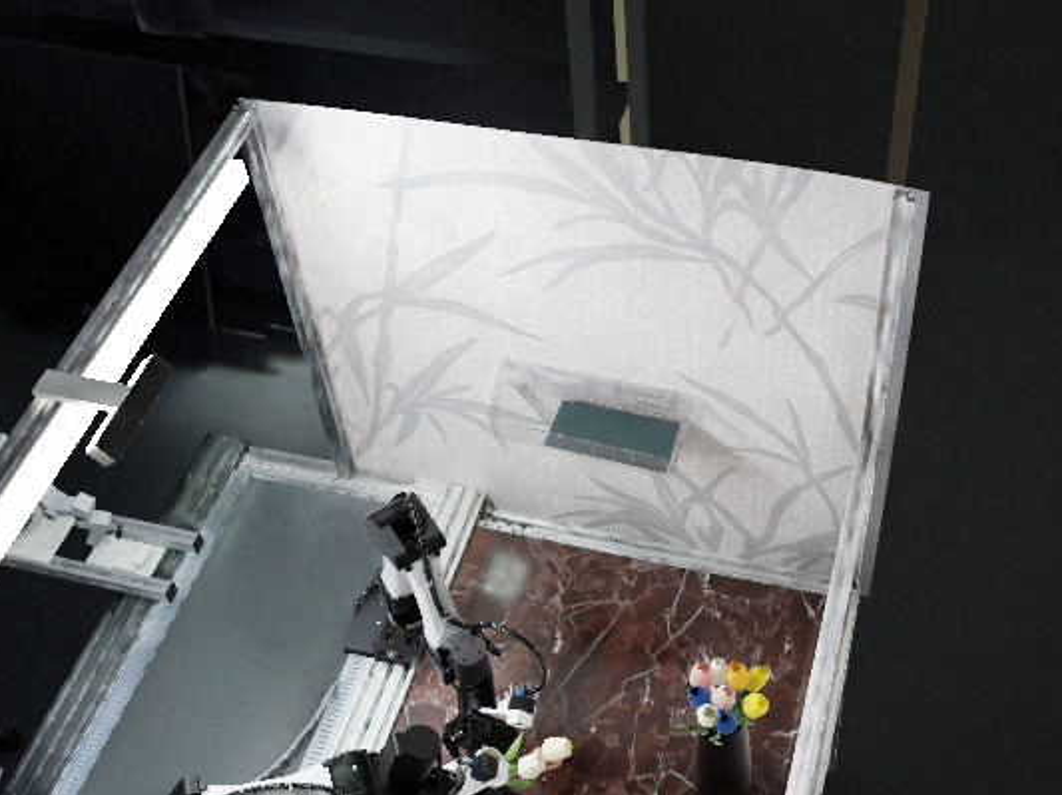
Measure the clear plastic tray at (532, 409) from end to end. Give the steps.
Physical size ≈ 34.6 cm
Edges: (492, 395), (682, 439)
Size in the image = sqrt((682 - 492)^2 + (439 - 395)^2) = 195 px
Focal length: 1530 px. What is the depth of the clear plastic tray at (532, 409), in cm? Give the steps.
Distance from the camera = focal length * physical size / size in the image = 1530 * 34.6 / 195 = 271.5 cm
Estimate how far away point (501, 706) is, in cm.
243.5
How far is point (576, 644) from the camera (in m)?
2.77
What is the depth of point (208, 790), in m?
2.11
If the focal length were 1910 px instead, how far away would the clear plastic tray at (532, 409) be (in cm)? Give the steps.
Distance from the camera = focal length * physical size / size in the image = 1910 * 34.6 / 195 = 338.9 cm
